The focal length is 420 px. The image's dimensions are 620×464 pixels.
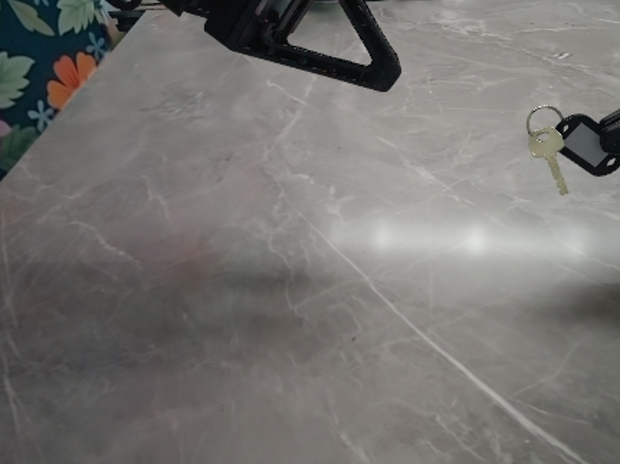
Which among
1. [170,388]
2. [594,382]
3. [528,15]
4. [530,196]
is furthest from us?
[528,15]

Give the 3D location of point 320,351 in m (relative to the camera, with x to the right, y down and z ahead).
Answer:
(0.007, 0.067, 0.244)

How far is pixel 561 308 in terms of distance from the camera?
9.03 inches

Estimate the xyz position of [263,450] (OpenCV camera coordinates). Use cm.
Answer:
(-2.1, 10.7, 22.1)

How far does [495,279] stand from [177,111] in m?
0.32

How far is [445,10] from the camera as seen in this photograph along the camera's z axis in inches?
17.24

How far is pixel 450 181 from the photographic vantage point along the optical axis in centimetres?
29.7

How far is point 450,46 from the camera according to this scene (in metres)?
0.40

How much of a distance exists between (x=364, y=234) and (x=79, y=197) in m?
0.23

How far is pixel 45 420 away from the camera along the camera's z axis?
25.3 cm

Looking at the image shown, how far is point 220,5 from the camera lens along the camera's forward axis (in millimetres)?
180

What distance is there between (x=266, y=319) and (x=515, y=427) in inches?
5.74

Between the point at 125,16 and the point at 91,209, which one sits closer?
the point at 91,209

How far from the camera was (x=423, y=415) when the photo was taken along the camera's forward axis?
21.4 centimetres

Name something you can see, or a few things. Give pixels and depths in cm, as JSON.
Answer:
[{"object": "black key tag", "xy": [580, 132], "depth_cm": 19.5}]

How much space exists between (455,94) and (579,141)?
0.17 m

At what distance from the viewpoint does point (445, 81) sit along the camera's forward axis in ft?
1.20

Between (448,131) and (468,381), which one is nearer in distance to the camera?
(468,381)
